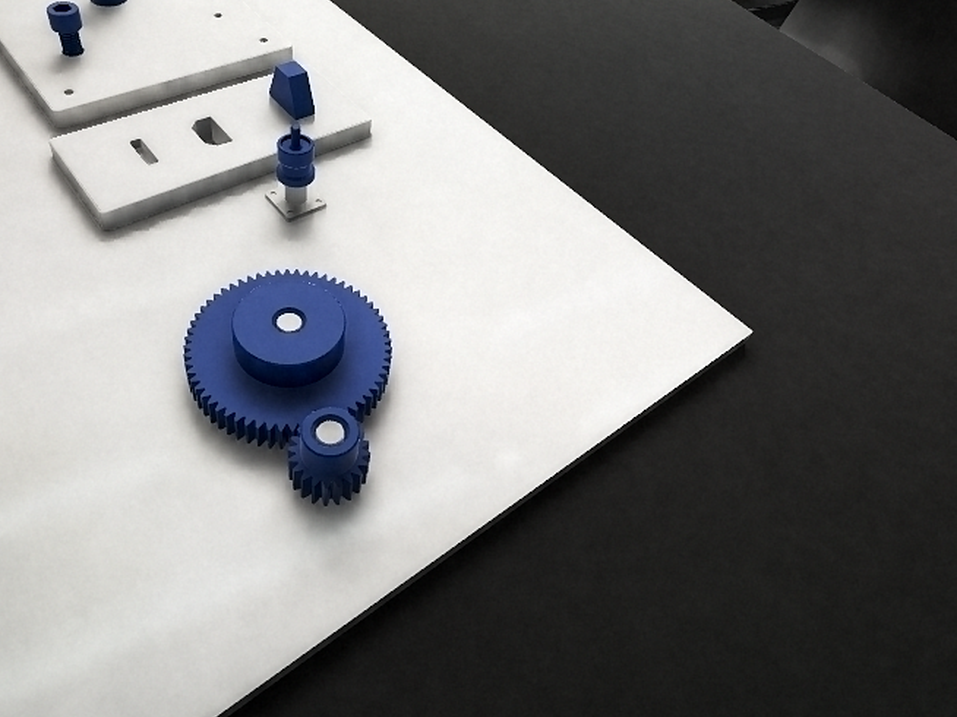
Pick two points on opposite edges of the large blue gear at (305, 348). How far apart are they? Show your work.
Real size: about 6.2 cm
Opposite edges: (190, 387), (384, 322)
Size in pixels = sqrt((384 - 190)^2 + (387 - 322)^2) = 205 px
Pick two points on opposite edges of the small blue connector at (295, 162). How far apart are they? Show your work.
Real size: about 2.2 cm
Opposite edges: (295, 124), (295, 186)
Size in pixels = 186 - 124 = 62 px
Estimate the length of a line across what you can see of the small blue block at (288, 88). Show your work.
Real size: about 2.2 cm
Opposite edges: (284, 63), (295, 119)
Size in pixels = sqrt((295 - 284)^2 + (119 - 63)^2) = 57 px
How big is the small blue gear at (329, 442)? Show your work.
Real size: about 2.7 cm
Opposite edges: (329, 406), (329, 502)
Size in pixels = 502 - 406 = 96 px
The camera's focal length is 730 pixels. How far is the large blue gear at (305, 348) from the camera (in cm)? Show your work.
Depth = focal length * real size / size in pixels = 730 * 6.2 / 205 = 22.1 cm
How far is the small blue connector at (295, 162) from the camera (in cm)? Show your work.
Depth = focal length * real size / size in pixels = 730 * 2.2 / 62 = 25.9 cm
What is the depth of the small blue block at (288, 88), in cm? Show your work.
Depth = focal length * real size / size in pixels = 730 * 2.2 / 57 = 28.2 cm
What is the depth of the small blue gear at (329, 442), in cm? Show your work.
Depth = focal length * real size / size in pixels = 730 * 2.7 / 96 = 20.5 cm
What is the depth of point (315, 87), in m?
0.317
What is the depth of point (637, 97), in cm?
36.5
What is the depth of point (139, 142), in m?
0.284
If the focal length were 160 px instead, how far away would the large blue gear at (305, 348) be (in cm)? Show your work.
Depth = focal length * real size / size in pixels = 160 * 6.2 / 205 = 4.8 cm
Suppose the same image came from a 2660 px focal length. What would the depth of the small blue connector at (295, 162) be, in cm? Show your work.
Depth = focal length * real size / size in pixels = 2660 * 2.2 / 62 = 94.4 cm
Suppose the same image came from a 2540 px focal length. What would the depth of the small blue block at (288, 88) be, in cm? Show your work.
Depth = focal length * real size / size in pixels = 2540 * 2.2 / 57 = 98.0 cm
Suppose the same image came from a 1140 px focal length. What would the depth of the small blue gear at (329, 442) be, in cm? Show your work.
Depth = focal length * real size / size in pixels = 1140 * 2.7 / 96 = 32.1 cm
